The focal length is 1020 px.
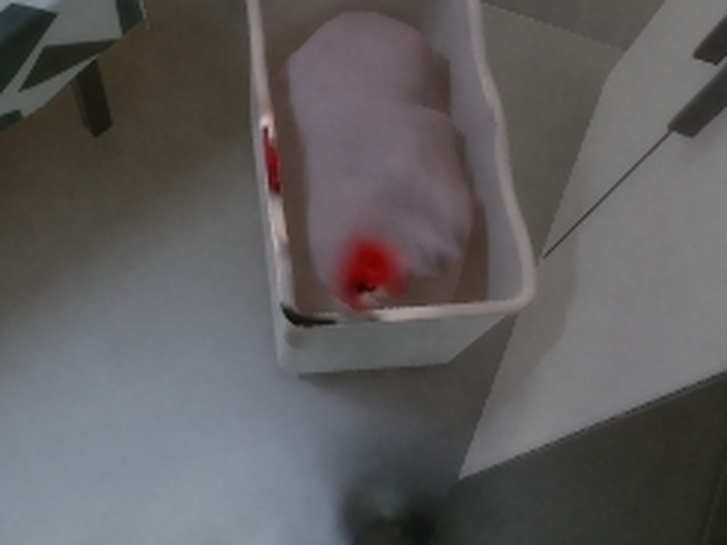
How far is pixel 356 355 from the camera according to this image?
136.1 cm

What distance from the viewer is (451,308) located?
1.145m

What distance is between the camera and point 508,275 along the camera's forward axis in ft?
4.012

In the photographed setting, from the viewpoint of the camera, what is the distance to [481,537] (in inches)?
45.11

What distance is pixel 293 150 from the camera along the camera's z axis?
4.204 ft

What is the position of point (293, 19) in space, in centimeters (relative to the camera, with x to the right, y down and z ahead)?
(-9.6, -33.2, 134.4)

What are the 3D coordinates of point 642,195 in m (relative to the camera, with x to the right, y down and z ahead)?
(0.261, -0.081, 1.119)

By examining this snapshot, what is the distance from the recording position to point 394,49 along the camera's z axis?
1278 millimetres

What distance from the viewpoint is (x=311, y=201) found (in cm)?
123.2

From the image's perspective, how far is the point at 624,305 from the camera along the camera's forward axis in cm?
100.9

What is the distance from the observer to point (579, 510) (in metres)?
0.861

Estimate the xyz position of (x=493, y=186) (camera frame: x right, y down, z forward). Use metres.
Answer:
(0.135, -0.101, 1.242)
